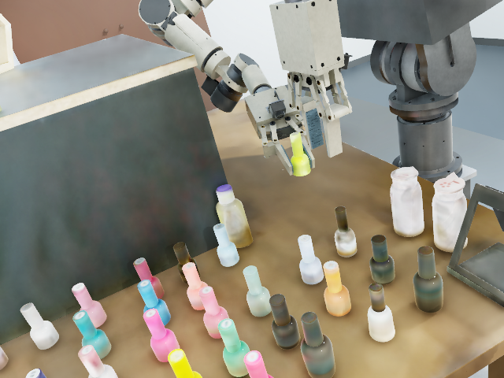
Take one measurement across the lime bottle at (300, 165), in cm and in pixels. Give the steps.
True size: about 3.1 cm
Endpoints: (299, 156), (302, 175)
Apparent size = sqrt((302 - 299)^2 + (175 - 156)^2) = 19 px
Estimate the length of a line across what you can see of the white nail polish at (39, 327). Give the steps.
True size: about 7.0 cm
Endpoints: (24, 305), (51, 346)
Apparent size = sqrt((51 - 24)^2 + (346 - 305)^2) = 49 px
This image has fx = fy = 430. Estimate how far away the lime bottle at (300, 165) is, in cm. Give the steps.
Depth = focal length * true size / apparent size = 430 * 3.1 / 19 = 70.2 cm
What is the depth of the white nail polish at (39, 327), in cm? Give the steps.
Depth = focal length * true size / apparent size = 430 * 7.0 / 49 = 61.4 cm
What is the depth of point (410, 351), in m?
0.457
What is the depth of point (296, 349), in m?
0.496
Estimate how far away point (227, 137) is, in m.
1.165
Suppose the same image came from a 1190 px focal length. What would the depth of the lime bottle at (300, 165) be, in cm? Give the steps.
Depth = focal length * true size / apparent size = 1190 * 3.1 / 19 = 194.2 cm
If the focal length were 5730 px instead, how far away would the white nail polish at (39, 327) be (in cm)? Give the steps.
Depth = focal length * true size / apparent size = 5730 * 7.0 / 49 = 818.6 cm
